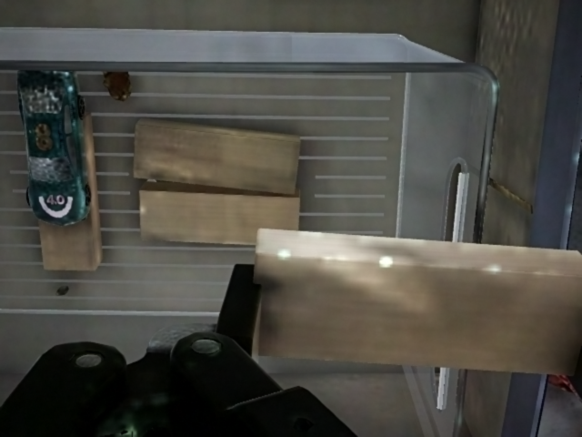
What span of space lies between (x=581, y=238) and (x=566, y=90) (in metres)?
0.156

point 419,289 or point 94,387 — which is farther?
point 419,289

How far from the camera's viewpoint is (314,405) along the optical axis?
0.301 ft

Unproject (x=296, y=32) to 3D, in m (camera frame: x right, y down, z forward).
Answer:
(0.002, -0.085, 0.308)

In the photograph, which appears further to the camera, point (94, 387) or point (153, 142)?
point (153, 142)

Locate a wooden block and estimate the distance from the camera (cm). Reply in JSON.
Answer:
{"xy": [526, 326], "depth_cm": 14.9}

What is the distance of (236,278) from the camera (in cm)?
14.7

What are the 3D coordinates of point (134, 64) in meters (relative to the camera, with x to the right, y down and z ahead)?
(-0.044, -0.043, 0.189)

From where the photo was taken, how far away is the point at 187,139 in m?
0.306

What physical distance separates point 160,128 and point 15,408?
22.2 centimetres

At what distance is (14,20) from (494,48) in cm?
21.3

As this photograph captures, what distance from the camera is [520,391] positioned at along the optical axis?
25.7cm

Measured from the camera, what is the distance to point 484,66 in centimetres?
19.0

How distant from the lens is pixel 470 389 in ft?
1.055

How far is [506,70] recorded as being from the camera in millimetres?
271

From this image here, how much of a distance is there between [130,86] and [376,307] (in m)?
0.205

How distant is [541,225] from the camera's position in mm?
235

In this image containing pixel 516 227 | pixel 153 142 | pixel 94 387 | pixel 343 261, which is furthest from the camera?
pixel 153 142
